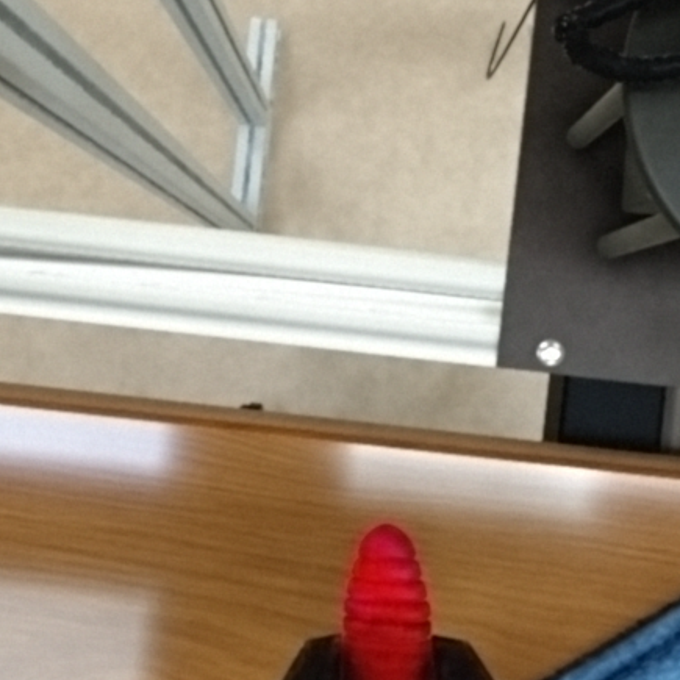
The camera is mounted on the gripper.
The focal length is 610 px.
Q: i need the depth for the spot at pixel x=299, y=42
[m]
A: 0.88
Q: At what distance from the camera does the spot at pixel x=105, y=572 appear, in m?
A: 0.25
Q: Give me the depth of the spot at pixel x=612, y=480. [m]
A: 0.23
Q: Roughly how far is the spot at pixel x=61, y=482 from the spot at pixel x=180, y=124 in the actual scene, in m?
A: 0.75
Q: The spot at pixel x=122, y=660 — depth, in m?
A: 0.25
